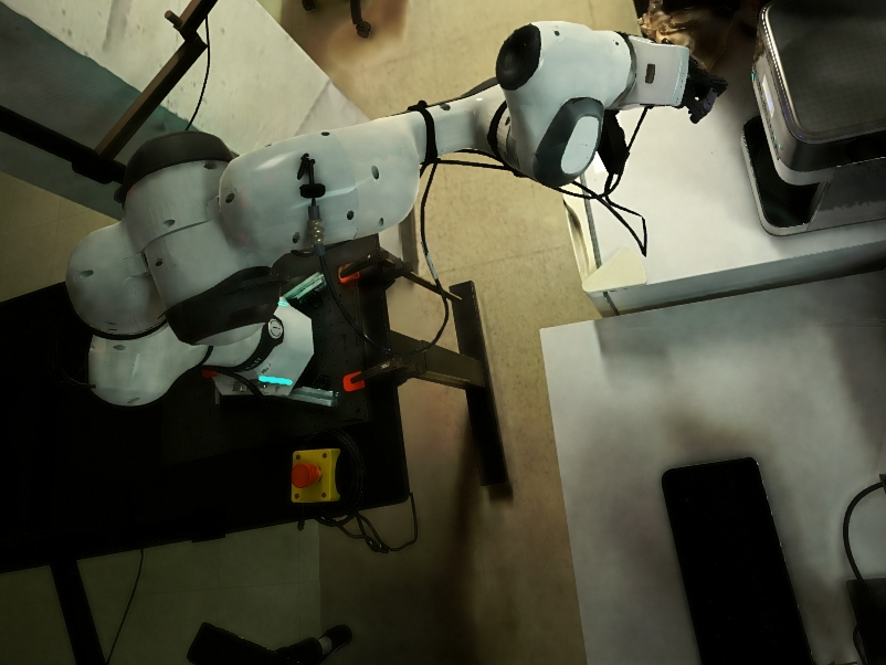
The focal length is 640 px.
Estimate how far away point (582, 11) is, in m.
2.286
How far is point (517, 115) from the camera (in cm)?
69.6
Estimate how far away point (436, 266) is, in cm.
217.1
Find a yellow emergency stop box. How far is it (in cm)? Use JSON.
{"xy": [307, 466], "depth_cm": 103.1}
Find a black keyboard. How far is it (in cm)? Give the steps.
Pixel: (741, 558)
Edges: (682, 580), (784, 557)
Span in the image = sqrt((784 - 682)^2 + (580 - 557)^2) = 105 px
Real span: about 16.3 cm
Depth = focal length * real span / span in the image = 640 * 16.3 / 105 = 99.4 cm
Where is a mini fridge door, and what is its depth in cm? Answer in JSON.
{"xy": [586, 223], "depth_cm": 116.5}
